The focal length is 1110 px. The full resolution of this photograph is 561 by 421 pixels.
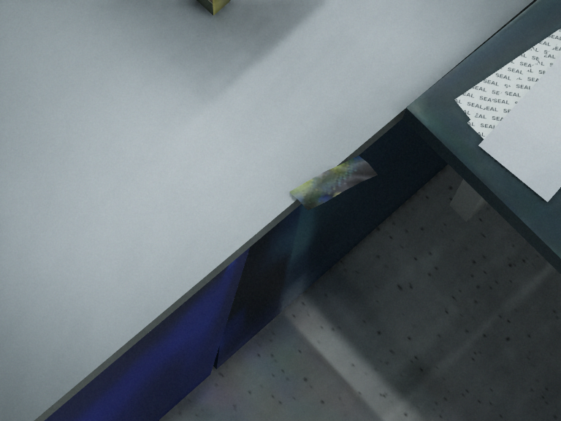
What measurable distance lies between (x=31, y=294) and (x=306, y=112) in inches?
14.02

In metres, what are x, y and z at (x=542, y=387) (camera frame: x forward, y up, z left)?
(1.746, -0.277, -0.410)

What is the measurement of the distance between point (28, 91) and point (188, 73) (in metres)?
0.178

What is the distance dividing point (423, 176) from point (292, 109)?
0.615m

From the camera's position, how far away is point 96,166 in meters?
1.209

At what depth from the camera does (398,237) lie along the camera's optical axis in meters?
1.818

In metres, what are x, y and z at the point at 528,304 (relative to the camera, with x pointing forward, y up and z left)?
(1.788, -0.151, -0.398)

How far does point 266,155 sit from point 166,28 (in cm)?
19.0

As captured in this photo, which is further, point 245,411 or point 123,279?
point 245,411

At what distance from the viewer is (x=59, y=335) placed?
1.149 meters

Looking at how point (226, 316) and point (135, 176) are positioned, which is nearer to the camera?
point (135, 176)

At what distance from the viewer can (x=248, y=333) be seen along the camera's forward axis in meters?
1.730

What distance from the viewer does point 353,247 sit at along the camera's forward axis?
1805 mm

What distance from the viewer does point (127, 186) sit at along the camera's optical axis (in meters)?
1.203

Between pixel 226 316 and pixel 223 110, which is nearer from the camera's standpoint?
pixel 223 110

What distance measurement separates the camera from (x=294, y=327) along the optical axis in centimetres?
176.5

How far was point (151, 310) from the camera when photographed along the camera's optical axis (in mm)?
1160

